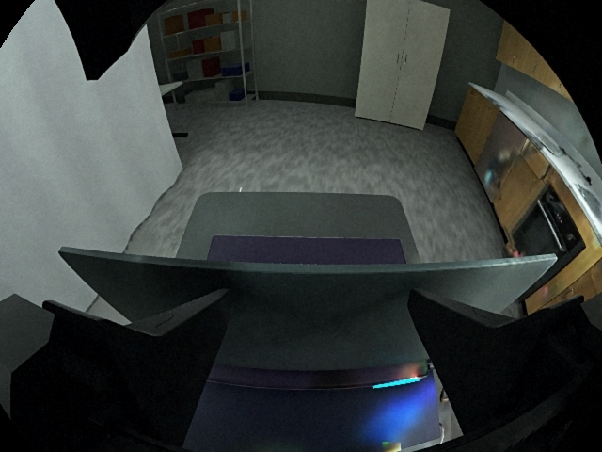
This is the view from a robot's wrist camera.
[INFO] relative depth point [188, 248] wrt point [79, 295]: -55.4 centimeters
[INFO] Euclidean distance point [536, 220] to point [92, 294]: 323.8 centimeters
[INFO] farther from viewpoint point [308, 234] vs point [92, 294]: point [92, 294]
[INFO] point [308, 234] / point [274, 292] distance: 47.7 centimeters
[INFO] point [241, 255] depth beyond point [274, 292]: 27.3 centimeters
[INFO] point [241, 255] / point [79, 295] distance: 164.7 centimeters
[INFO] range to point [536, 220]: 114.6 centimeters
